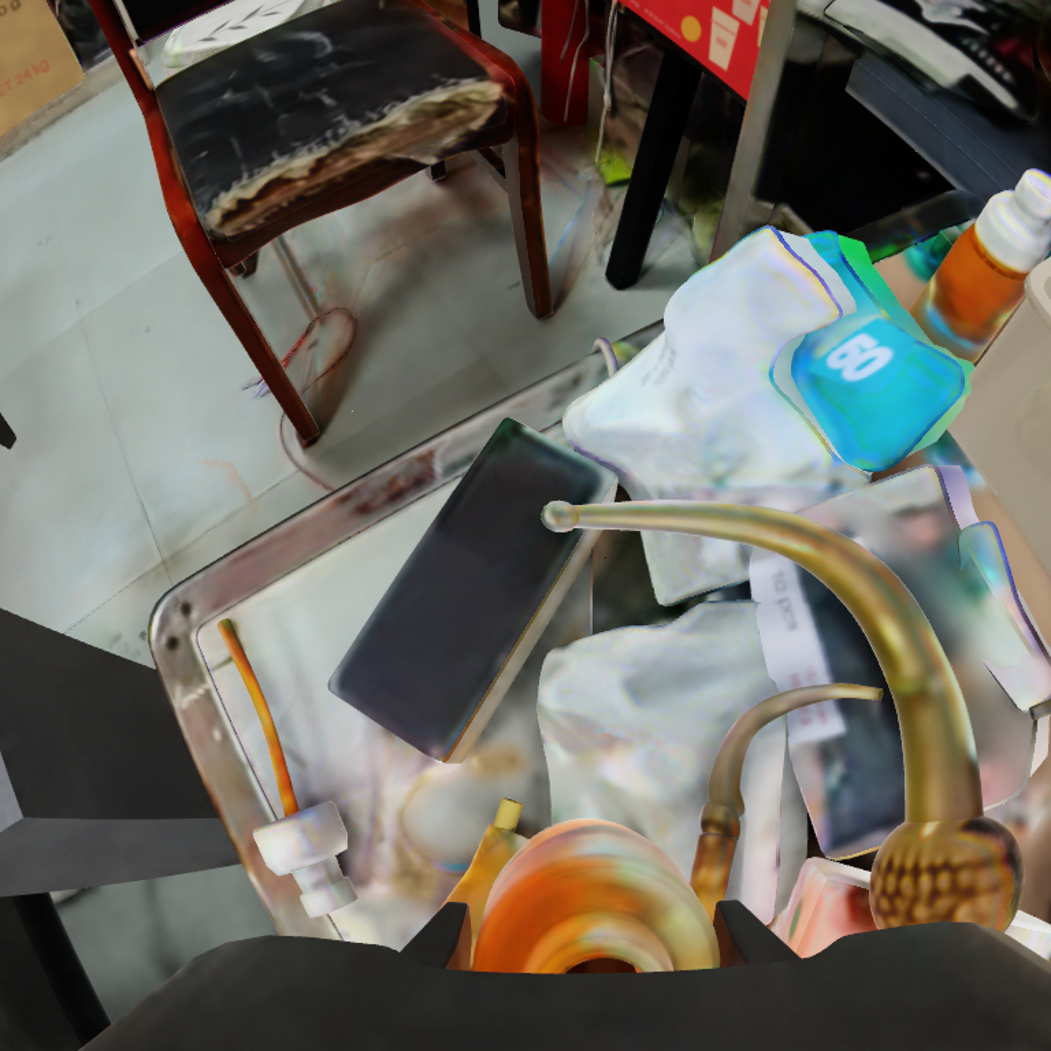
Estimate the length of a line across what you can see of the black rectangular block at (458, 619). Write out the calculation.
True size ~ 12.8 cm
Edge pixels: (390, 730), (566, 447)
Size in pixels = sqrt((566 - 390)**2 + (730 - 447)**2) = 333 px
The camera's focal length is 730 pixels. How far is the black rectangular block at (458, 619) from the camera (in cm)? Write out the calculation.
Depth = focal length * true size / size in pixels = 730 * 12.8 / 333 = 28.1 cm
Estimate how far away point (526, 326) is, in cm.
115.1
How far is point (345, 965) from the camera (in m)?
0.025
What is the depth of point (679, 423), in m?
0.273
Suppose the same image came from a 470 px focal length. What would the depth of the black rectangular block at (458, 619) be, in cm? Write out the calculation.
Depth = focal length * true size / size in pixels = 470 * 12.8 / 333 = 18.1 cm
